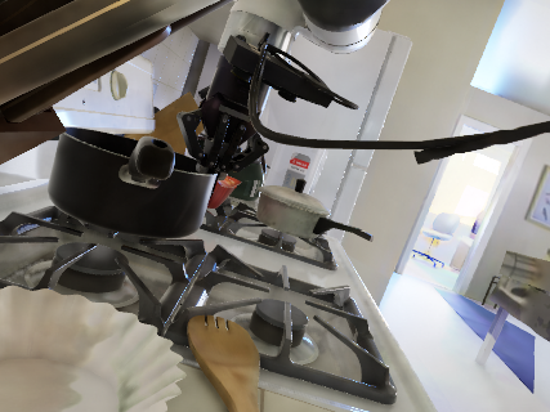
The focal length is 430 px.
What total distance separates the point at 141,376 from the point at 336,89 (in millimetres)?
1658

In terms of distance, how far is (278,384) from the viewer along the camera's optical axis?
38.3 centimetres

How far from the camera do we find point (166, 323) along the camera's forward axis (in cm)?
41.1

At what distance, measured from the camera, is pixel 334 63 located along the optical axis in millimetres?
1779

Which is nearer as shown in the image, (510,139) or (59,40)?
(59,40)

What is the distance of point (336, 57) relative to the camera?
69.88 inches

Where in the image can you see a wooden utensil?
(232,379)

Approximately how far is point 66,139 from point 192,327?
0.244 metres

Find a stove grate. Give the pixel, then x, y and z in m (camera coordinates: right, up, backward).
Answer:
[387, 390], at (0.106, -0.175, -0.408)

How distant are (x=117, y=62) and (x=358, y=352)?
35.3 centimetres

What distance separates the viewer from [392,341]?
1.804 ft

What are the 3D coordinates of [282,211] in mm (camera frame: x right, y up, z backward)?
(16, -11, -842)

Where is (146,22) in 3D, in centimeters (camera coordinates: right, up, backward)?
(-5.1, 7.2, -17.3)

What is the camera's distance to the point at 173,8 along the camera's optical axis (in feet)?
0.564

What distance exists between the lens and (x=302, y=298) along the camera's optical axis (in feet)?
2.107

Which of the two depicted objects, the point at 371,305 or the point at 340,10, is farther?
the point at 371,305

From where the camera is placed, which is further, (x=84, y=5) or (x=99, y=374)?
(x=99, y=374)

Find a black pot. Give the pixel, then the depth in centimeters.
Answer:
[128, 192], 45.3 centimeters

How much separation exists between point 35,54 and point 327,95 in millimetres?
379

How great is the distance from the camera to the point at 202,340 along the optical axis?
37.7 centimetres
